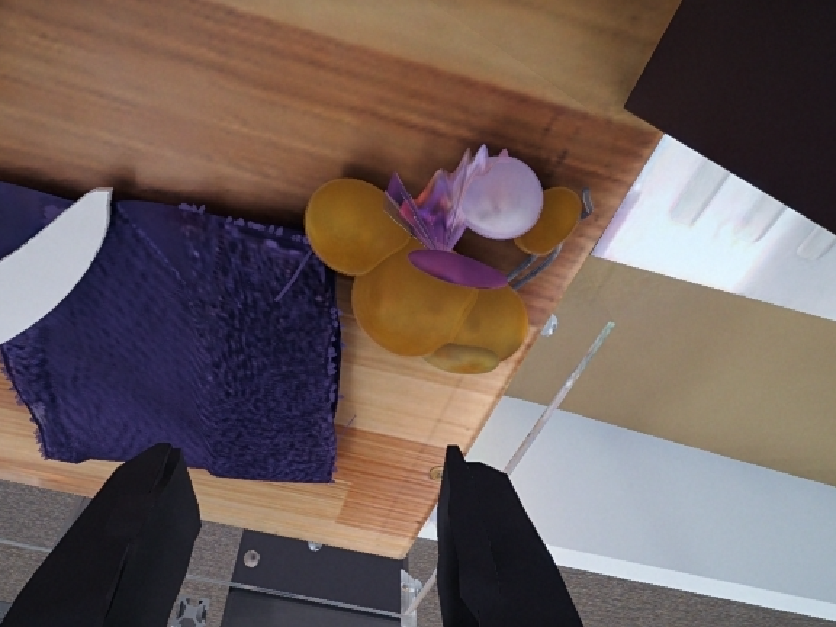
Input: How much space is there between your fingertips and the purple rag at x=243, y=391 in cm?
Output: The distance from the fingertips to the purple rag at x=243, y=391 is 5.6 cm.
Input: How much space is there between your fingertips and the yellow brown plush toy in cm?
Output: The distance from the fingertips to the yellow brown plush toy is 4.7 cm.
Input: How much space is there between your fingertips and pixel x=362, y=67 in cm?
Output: The distance from the fingertips to pixel x=362, y=67 is 8.9 cm.
